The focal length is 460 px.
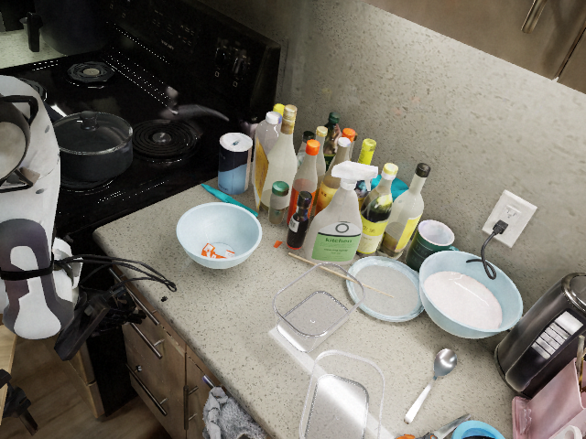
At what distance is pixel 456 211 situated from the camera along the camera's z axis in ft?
3.493

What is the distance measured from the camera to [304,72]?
1.225 meters

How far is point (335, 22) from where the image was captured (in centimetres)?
109.2

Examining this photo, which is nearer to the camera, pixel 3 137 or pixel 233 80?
pixel 3 137

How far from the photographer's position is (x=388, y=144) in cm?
112.4

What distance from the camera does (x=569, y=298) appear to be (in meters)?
0.776

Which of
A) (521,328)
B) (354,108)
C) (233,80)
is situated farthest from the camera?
(233,80)

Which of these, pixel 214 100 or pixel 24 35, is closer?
pixel 214 100

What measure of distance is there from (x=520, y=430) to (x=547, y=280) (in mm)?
317

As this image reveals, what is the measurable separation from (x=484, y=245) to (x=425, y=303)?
0.172 m

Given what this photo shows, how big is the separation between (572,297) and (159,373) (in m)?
1.012

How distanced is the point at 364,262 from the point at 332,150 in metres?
0.304

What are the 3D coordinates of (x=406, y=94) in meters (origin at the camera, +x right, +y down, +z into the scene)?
(0.256, -0.282, 1.035)

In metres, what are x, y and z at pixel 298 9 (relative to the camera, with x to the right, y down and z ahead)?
(0.015, -0.529, 1.154)

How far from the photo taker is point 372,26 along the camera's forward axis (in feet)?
3.368

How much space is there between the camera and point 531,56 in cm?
55.8

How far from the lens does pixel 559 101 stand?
0.821 meters
